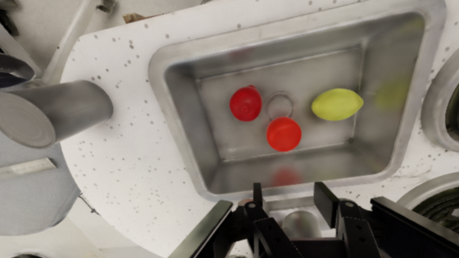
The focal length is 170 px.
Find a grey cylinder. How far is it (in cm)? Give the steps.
Location: (24, 115)
Edge pixels: (46, 85), (54, 144)
Span in the image = sqrt((54 - 46)^2 + (144 - 85)^2) = 60 px
Actual span: about 4.6 cm
Depth = focal length * actual span / span in the image = 170 * 4.6 / 60 = 13.0 cm
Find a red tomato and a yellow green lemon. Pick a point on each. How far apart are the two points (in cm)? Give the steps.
Red tomato: pixel (279, 131), depth: about 21.7 cm
Yellow green lemon: pixel (337, 110), depth: about 20.5 cm
Gap across the image: about 7.1 cm
Depth gap = 21.7 - 20.5 = 1.2 cm
Straight-line distance = sqrt(gap across the image^2 + depth gap^2) = sqrt(7.1^2 + 1.2^2) = 7.2 cm
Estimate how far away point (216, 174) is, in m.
0.256
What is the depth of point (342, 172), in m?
0.221
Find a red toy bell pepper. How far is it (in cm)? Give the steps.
Location: (242, 105)
Edge pixels: (238, 88), (253, 119)
Span in the image = sqrt((253 - 238)^2 + (119 - 88)^2) = 34 px
Actual span: about 3.9 cm
Depth = focal length * actual span / span in the image = 170 * 3.9 / 34 = 19.5 cm
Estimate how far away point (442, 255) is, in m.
0.072
